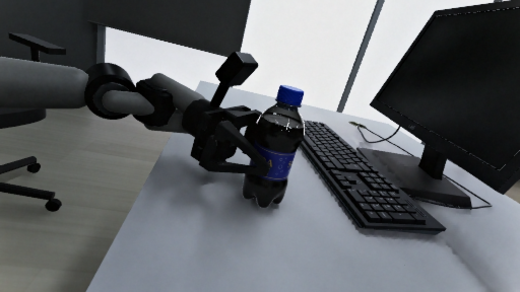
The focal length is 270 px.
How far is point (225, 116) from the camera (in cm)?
35.7
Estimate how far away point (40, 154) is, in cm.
160.5
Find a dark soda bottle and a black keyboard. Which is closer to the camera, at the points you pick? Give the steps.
Dark soda bottle: pixel (273, 125), depth ≈ 31.3 cm
Black keyboard: pixel (377, 207), depth ≈ 39.5 cm
Depths: 31.3 < 39.5
Closer: dark soda bottle
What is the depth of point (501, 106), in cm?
40.5
